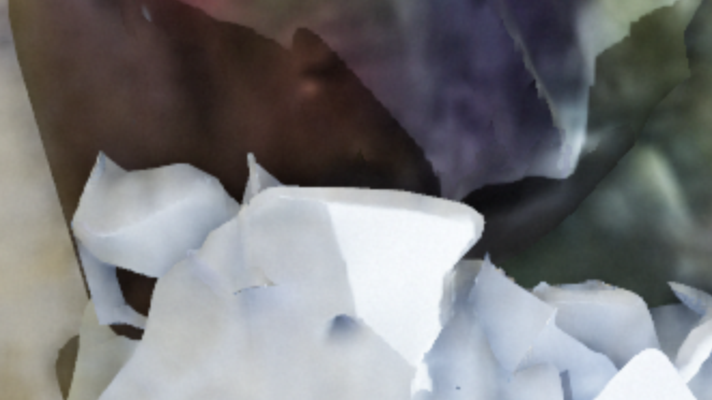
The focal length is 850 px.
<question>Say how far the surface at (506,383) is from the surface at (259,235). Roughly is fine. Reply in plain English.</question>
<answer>It's about 7 centimeters.</answer>
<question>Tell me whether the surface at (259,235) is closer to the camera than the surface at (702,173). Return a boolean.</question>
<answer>true</answer>
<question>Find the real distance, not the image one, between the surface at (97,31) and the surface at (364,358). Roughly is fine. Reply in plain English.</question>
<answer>Somewhere around 12 centimeters.</answer>
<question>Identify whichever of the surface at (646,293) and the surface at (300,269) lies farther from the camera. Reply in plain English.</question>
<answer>Probably the surface at (646,293).</answer>
